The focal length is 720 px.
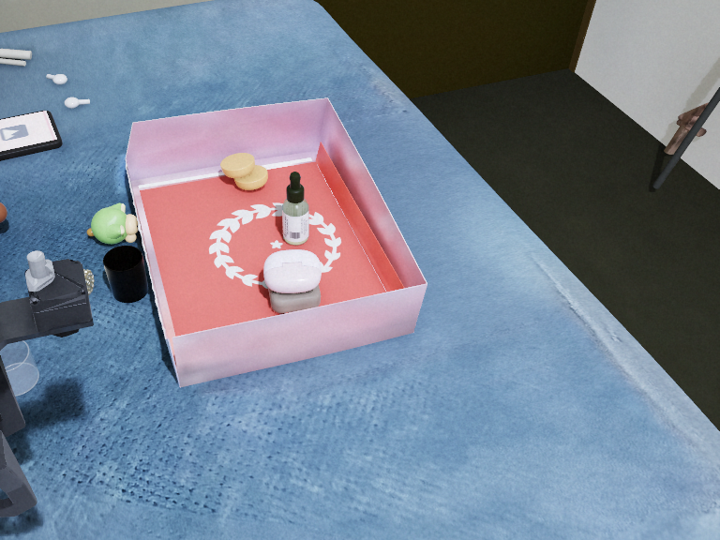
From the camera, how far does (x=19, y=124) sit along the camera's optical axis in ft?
2.87

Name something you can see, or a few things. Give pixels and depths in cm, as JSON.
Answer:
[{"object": "phone", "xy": [12, 143], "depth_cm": 84.6}, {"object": "small glass bottle", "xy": [299, 231], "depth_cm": 73.9}, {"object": "green toy", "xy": [107, 225], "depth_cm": 72.2}, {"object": "black cup", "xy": [126, 259], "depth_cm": 69.4}, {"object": "white earbud case", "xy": [280, 277], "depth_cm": 66.4}, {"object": "tan round lid", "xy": [229, 166], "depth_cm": 80.0}]

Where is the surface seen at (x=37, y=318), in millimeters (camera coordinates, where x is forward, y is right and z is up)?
(330, -148, -22)

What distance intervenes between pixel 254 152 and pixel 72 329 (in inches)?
21.14

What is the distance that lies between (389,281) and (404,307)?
0.07 meters

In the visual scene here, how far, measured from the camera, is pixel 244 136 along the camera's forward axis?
836 mm

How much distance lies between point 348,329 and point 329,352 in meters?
0.03

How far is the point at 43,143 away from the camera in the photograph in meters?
0.85

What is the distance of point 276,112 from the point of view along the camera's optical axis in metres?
0.83

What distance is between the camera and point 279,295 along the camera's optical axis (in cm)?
67.6

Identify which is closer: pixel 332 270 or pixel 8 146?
pixel 332 270

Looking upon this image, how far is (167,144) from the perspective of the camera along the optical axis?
2.646ft

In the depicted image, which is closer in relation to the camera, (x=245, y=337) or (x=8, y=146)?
(x=245, y=337)

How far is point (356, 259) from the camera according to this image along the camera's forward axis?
0.75 metres

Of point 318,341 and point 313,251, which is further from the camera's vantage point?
point 313,251

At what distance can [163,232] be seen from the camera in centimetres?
76.0

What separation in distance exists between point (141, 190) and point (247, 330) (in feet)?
0.97

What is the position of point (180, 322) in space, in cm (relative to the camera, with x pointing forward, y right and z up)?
(67.4, -16.8, -5.0)
